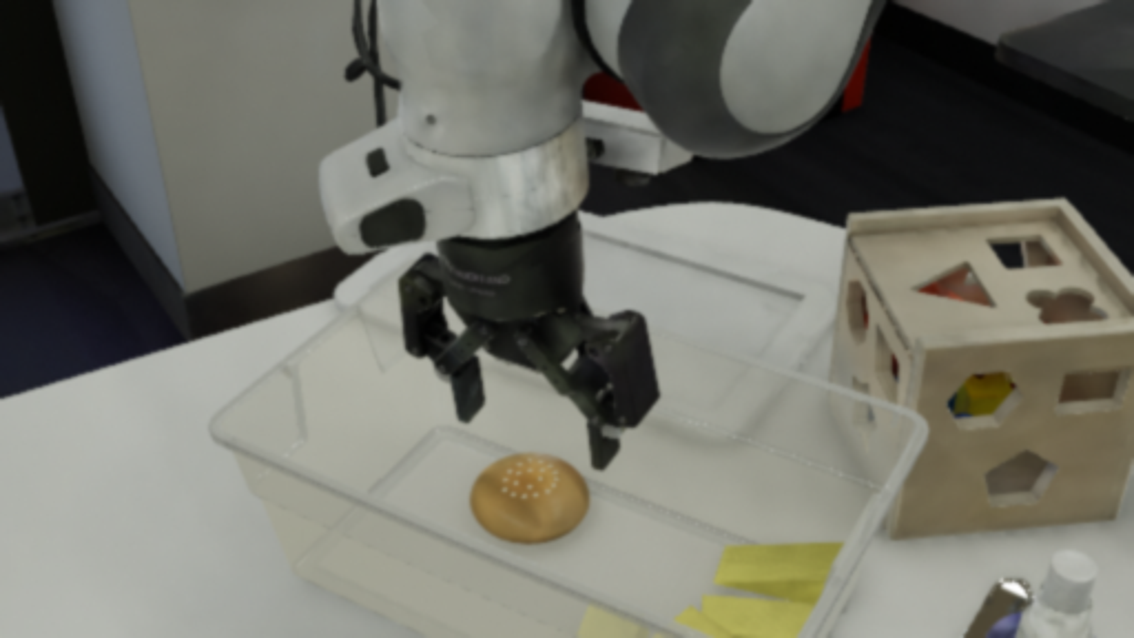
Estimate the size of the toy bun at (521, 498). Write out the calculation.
Physical span ≈ 7.1 cm
Endpoints: (469, 498), (588, 498)
Span in the image = 588 − 469 = 119 px
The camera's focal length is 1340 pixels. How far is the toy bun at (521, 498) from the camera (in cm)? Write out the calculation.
Distance from the camera = focal length × physical span / span in the image = 1340 × 7.1 / 119 = 79.9 cm
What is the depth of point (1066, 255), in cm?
79.6
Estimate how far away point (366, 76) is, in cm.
215.1
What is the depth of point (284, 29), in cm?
203.5
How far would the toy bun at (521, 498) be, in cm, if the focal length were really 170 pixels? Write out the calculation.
Distance from the camera = focal length × physical span / span in the image = 170 × 7.1 / 119 = 10.1 cm
